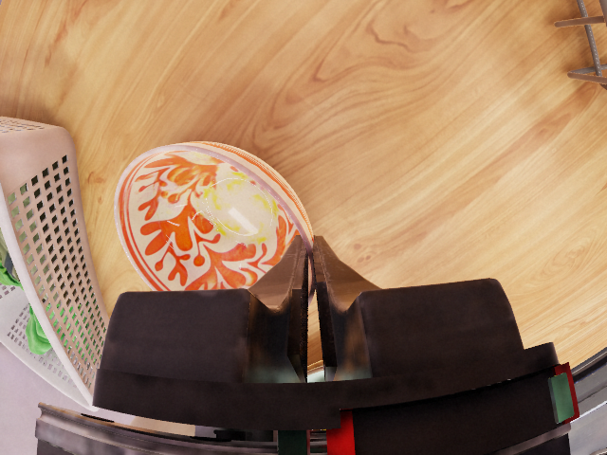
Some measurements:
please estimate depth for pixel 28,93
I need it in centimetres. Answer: 19.6 cm
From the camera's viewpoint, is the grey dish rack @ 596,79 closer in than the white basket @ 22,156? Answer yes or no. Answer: yes
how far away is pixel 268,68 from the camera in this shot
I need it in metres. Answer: 0.161 m
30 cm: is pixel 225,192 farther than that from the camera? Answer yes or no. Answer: no
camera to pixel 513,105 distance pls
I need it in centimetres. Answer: 14.1 cm
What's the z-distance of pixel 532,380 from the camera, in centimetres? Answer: 2.7 cm
